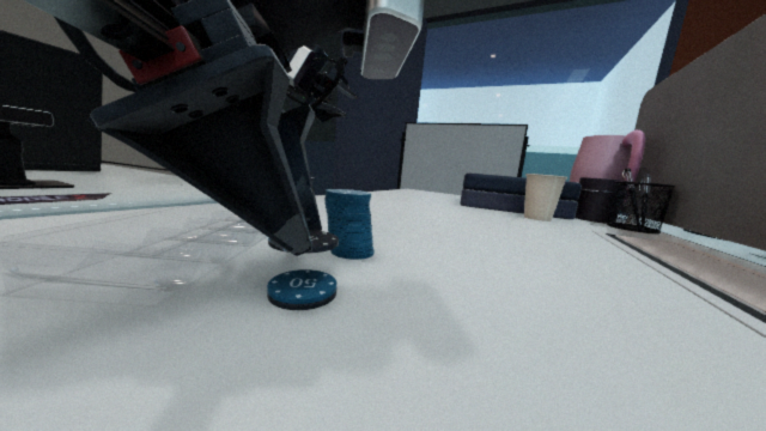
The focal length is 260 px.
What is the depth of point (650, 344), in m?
0.134
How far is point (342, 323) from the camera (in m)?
0.126
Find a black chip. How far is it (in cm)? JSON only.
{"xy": [330, 241], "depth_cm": 14.6}
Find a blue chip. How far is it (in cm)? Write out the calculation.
Position in the image: (310, 289)
Edges: (267, 286), (336, 286)
Size in the image = 336 - 267 = 69 px
True size ~ 3.7 cm
Depth = focal length * true size / size in the image = 260 * 3.7 / 69 = 13.9 cm
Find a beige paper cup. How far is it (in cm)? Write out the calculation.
Position in the image: (541, 200)
Edges: (542, 221), (546, 174)
Size in the image = sqrt((546 - 542)**2 + (221 - 174)**2) = 47 px
True size ~ 9.5 cm
Depth = focal length * true size / size in the image = 260 * 9.5 / 47 = 52.6 cm
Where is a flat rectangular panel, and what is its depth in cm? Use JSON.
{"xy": [687, 259], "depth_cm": 32.0}
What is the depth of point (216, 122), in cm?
10.7
